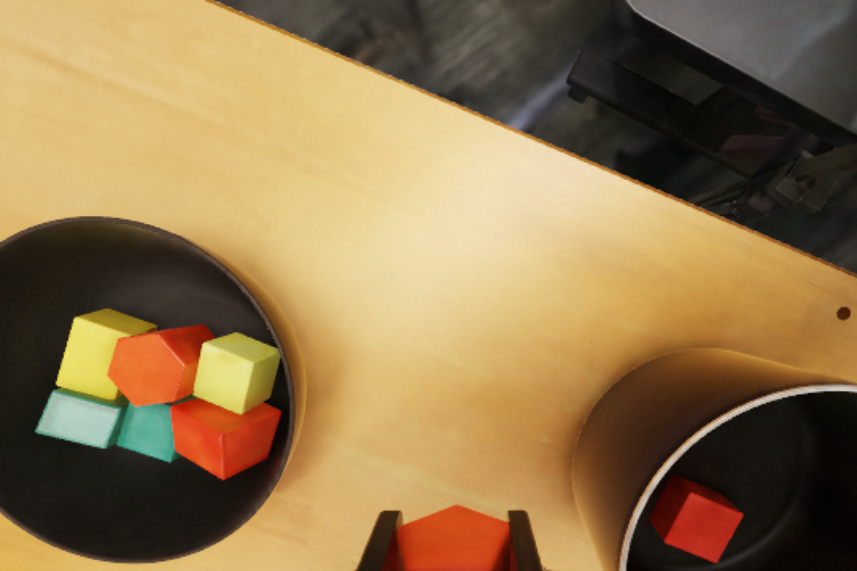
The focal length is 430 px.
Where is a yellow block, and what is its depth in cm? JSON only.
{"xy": [228, 371], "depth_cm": 23.3}
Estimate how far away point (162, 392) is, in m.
0.226
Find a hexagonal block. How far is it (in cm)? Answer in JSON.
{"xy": [132, 365], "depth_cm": 22.4}
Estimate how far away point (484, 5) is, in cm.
91.1
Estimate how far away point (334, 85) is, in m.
0.249
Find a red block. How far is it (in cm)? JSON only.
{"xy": [210, 442], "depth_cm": 22.4}
